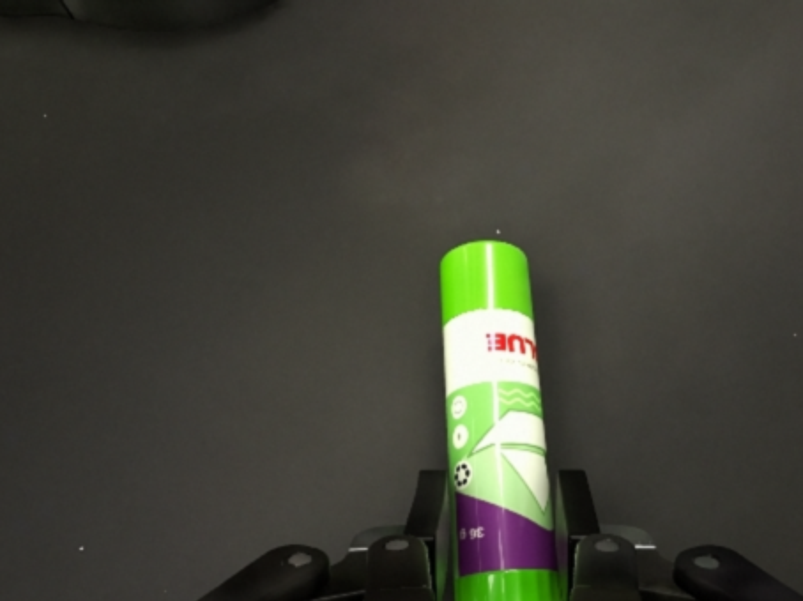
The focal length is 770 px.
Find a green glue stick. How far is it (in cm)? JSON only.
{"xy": [501, 342], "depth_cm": 20.7}
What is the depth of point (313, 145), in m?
0.284
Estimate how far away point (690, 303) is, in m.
0.257
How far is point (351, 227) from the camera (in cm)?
27.0
